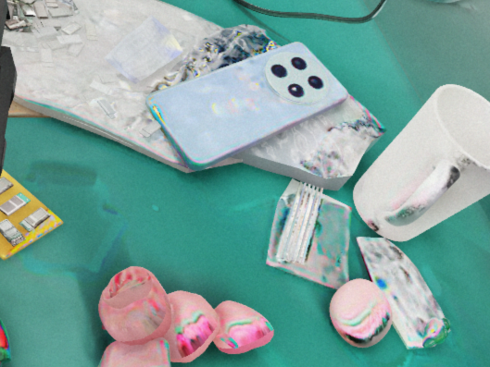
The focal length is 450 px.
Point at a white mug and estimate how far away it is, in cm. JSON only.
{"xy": [435, 149], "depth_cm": 31.3}
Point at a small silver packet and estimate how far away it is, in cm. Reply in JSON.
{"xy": [411, 294], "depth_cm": 37.1}
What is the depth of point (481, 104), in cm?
34.9
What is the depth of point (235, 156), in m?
0.36
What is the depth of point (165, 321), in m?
0.24
